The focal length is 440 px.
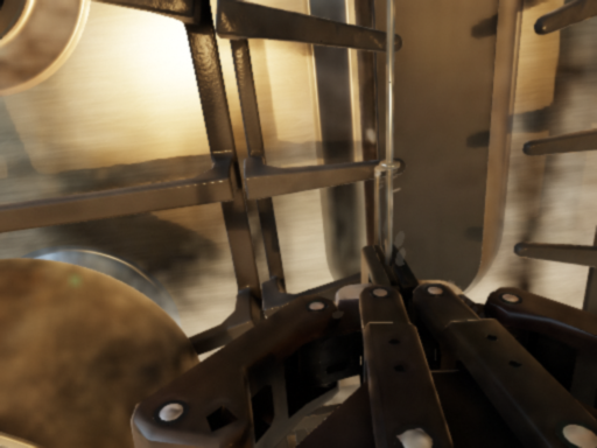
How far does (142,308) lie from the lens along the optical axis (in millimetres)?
197

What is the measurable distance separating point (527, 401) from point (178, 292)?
0.865ft

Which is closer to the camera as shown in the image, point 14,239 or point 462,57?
point 462,57

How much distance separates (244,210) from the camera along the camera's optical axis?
0.773ft

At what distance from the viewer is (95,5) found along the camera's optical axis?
0.234m

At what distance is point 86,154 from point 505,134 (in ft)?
0.856

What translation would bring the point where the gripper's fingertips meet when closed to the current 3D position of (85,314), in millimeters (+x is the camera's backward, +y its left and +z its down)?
(-2, 114, 18)

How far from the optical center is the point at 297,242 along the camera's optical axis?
300 mm

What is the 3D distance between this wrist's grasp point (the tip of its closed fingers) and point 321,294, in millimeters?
64

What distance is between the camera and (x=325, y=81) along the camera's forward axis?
256mm

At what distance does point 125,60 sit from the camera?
246mm

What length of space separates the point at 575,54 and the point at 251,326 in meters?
0.250

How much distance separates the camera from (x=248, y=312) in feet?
0.775

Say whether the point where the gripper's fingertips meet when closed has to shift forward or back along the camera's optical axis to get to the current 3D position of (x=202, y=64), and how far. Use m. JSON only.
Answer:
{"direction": "forward", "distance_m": 0.036}

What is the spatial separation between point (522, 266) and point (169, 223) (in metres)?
0.253

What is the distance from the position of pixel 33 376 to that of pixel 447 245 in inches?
8.76

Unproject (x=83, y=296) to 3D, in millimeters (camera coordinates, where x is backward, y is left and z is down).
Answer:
(-179, 88, 30)

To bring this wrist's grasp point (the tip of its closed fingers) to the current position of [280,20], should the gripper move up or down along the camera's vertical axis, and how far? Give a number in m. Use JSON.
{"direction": "up", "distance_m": 0.099}

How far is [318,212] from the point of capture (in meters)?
0.292

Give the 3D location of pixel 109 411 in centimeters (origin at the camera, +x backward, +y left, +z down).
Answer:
(-14.5, 6.2, 6.2)

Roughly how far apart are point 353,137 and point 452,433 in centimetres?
20.5

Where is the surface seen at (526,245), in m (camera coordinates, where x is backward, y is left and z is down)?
(-0.228, -0.118, 0.011)

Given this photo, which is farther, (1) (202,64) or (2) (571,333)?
(1) (202,64)

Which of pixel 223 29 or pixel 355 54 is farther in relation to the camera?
pixel 355 54

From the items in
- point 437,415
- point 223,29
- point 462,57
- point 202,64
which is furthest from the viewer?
point 462,57

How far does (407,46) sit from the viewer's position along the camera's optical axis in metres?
0.223

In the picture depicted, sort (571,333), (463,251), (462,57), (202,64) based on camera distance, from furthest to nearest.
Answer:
(463,251)
(462,57)
(202,64)
(571,333)
